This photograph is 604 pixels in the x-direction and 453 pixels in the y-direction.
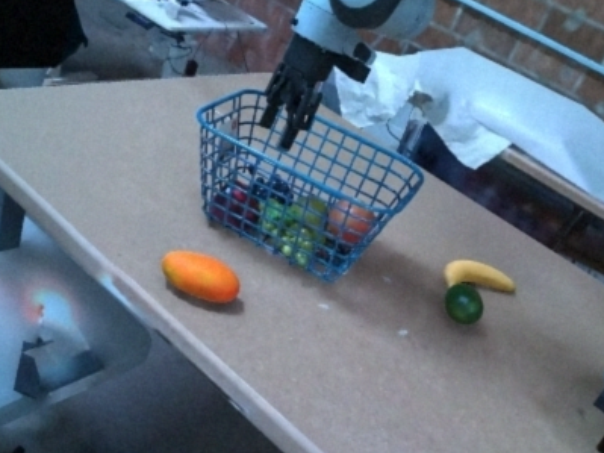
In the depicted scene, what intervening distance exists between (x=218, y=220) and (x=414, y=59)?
5.151ft

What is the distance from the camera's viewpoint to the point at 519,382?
42.12 inches

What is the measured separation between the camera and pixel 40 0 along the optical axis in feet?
8.255

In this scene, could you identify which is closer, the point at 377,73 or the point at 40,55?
the point at 377,73

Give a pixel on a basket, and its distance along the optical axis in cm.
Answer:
(224, 137), 102.9 cm

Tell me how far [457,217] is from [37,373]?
872mm

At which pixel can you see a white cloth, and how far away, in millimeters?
(545, 128), 2359 millimeters

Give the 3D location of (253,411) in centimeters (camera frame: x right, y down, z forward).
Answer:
(-5.8, 22.2, 86.1)

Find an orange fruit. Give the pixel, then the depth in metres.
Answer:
[208, 270], 0.957 metres

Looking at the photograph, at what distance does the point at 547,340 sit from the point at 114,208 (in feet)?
2.435

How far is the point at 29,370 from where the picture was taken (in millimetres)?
1148

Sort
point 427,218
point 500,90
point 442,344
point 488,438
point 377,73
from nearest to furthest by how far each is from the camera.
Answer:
point 488,438 → point 442,344 → point 427,218 → point 377,73 → point 500,90

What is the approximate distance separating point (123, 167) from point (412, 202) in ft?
1.987

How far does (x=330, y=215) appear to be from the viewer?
115.9 centimetres

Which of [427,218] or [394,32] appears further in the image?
[427,218]

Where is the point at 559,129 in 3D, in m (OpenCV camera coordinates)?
(0.867, -0.326, 2.396)

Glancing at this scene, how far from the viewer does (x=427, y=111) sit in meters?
2.086

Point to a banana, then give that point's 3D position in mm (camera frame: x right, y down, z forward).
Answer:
(482, 271), at (321, 81, 1269)

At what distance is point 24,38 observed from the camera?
2.557 m

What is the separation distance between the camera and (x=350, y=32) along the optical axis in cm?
102.6

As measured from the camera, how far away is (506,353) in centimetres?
112.4
